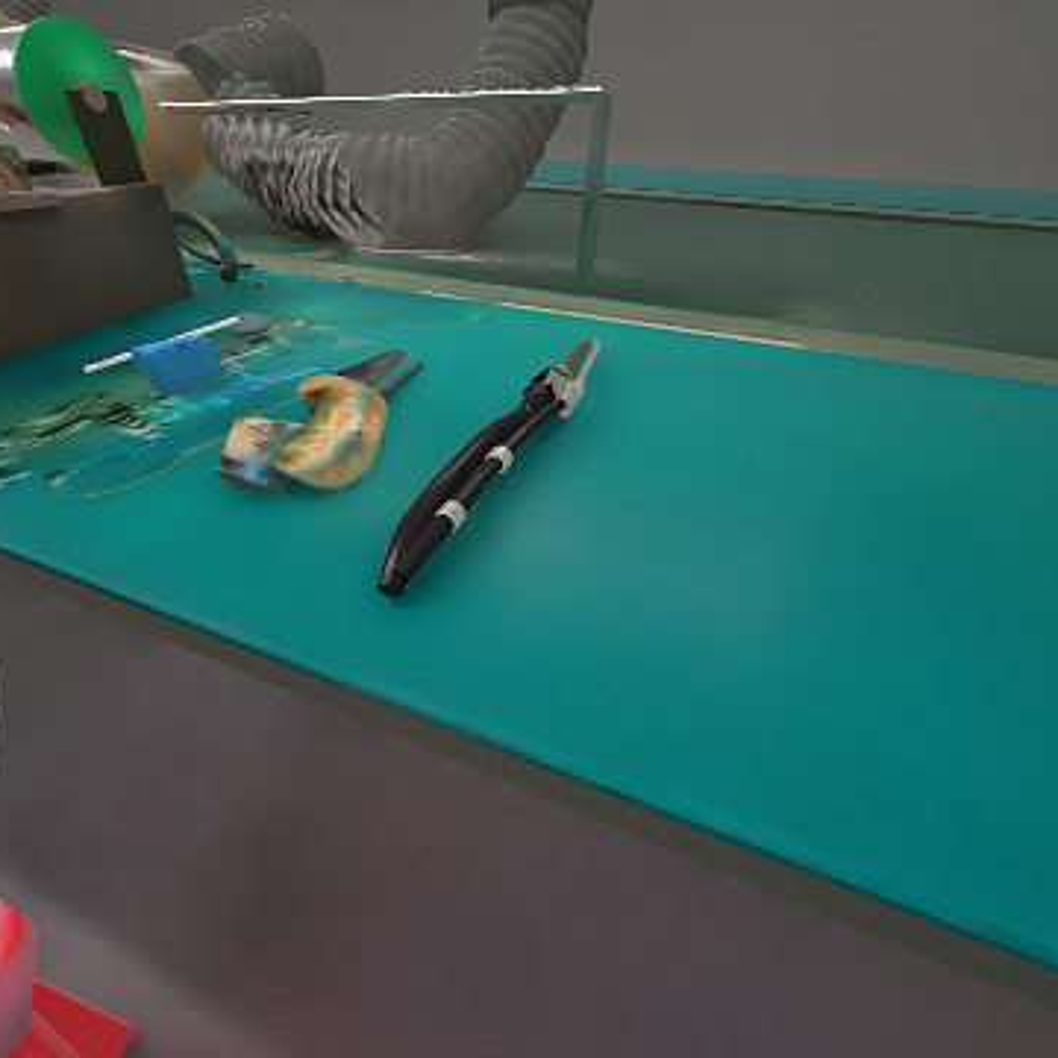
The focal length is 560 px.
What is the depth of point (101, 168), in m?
0.322
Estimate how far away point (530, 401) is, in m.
0.237
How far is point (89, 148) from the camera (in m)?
0.314
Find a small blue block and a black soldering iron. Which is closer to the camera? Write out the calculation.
Small blue block: at (157, 365), depth ≈ 26.0 cm
Black soldering iron: at (401, 559), depth ≈ 16.2 cm
Depths: 16.2 < 26.0
Closer: black soldering iron
